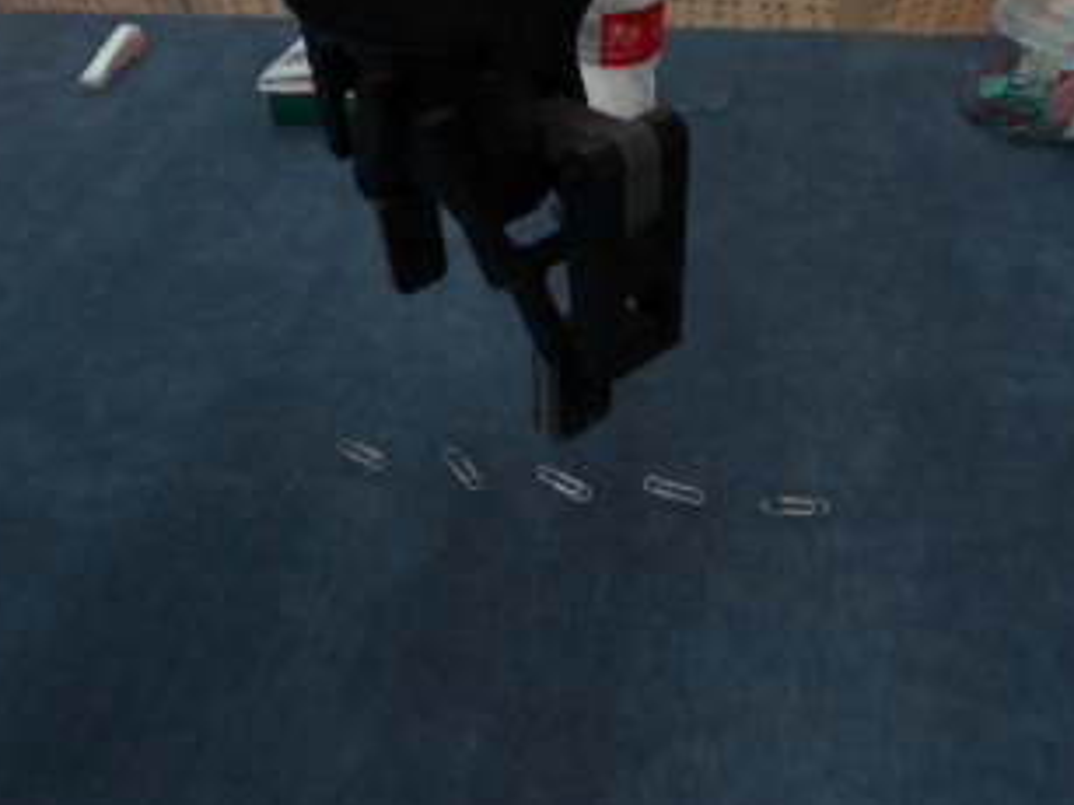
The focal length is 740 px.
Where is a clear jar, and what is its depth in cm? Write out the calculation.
Position in the image: (1047, 110)
Opposite edges: (1057, 139), (1067, 56)
Size in pixels = √((1067 − 1057)² + (139 − 56)²) = 84 px
Actual size ≈ 5.0 cm
Distance = focal length × actual size / size in pixels = 740 × 5.0 / 84 = 44.0 cm
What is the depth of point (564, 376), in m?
0.205
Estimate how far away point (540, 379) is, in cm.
21.0
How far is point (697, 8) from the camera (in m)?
1.123
